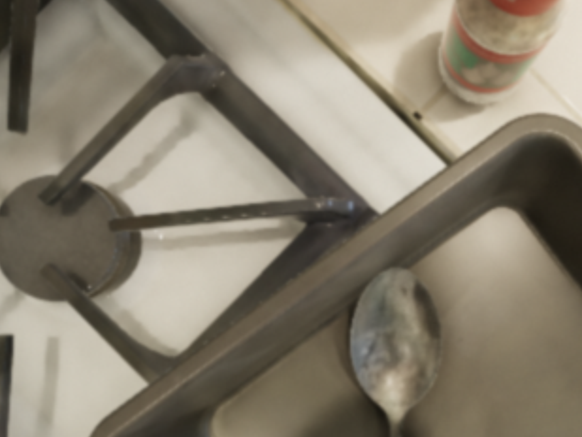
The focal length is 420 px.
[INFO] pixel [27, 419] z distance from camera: 285 millimeters.
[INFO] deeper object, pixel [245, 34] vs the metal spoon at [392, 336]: Pixel [245, 34].
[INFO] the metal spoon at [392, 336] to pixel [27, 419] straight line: 235 millimeters.
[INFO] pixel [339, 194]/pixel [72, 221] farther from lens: Pixel [72, 221].
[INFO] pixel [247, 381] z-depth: 196 millimeters.
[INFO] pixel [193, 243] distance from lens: 278 millimeters.
